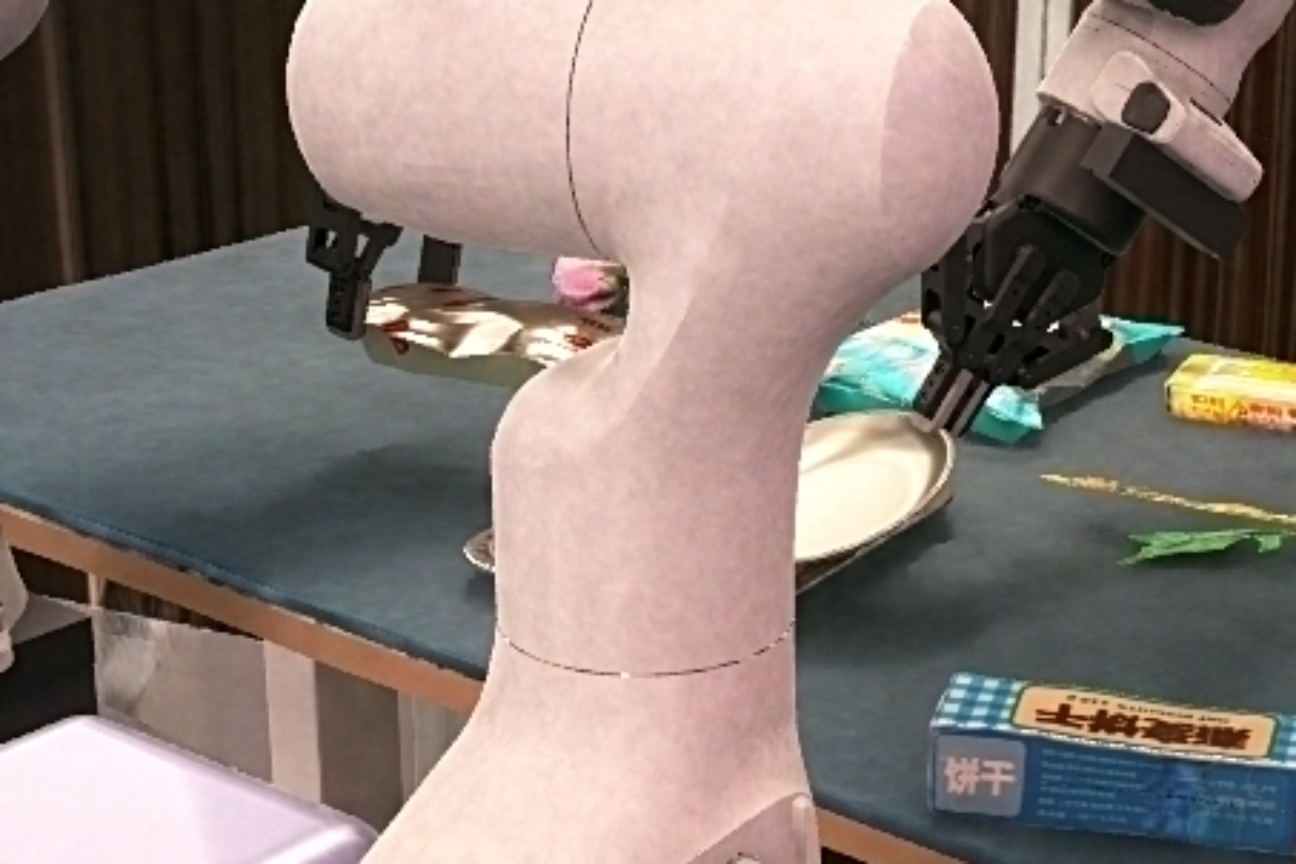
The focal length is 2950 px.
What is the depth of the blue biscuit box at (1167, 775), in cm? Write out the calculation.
Real span ≈ 6.0 cm
Edge pixels: (1161, 837), (1176, 703)
Span in pixels = sqrt((1176 - 1161)^2 + (837 - 703)^2) = 135 px
Distance = focal length * real span / span in pixels = 2950 * 6.0 / 135 = 131.1 cm
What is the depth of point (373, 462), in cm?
169.9
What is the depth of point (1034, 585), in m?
1.55
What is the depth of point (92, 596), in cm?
280.7
